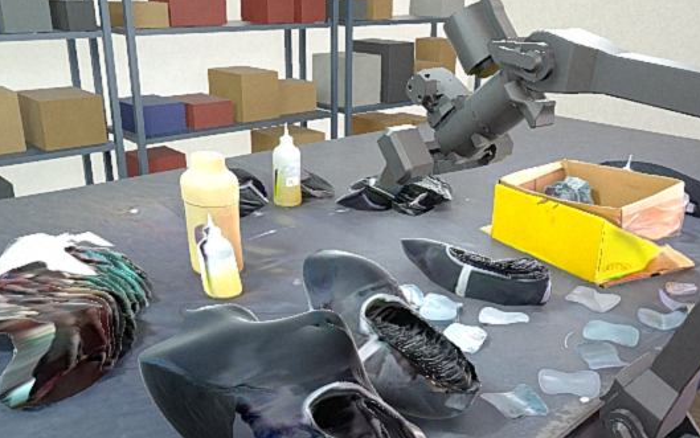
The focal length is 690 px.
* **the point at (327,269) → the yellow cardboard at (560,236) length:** 0.52 m
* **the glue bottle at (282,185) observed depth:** 1.61 m
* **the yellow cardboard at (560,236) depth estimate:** 1.24 m
